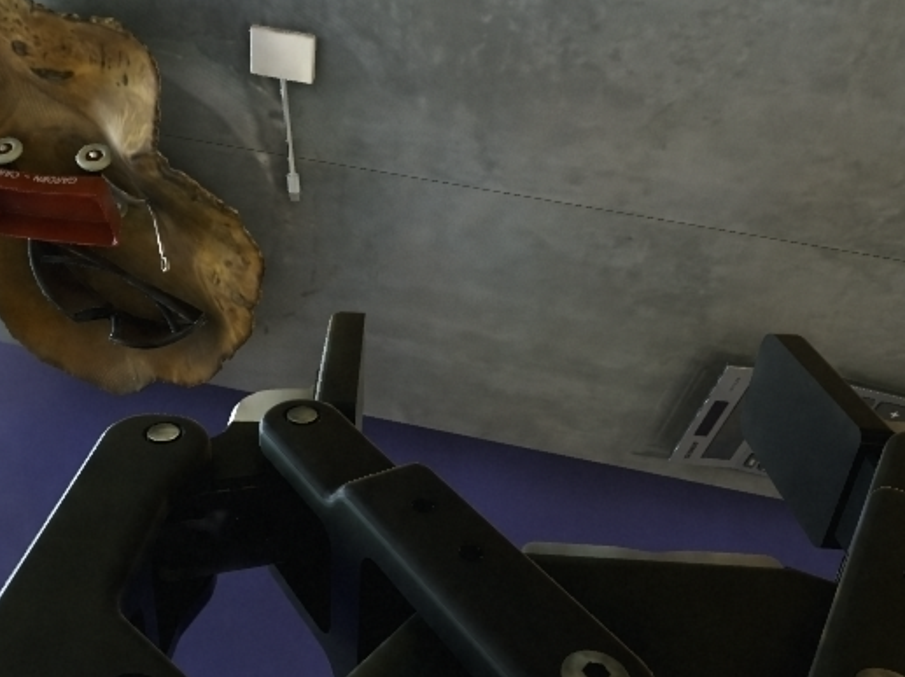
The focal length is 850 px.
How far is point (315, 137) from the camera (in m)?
0.53
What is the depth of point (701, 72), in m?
0.45
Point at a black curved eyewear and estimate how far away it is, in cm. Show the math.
Location: (65, 294)
Edges: (29, 256), (182, 339)
Apparent size = √((182 - 29)² + (339 - 256)²) = 174 px
True size ≈ 12.2 cm
Distance = focal length × true size / apparent size = 850 × 12.2 / 174 = 59.6 cm
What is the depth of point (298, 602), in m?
0.12
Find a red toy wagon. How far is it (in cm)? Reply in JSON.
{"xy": [65, 202], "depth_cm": 55.2}
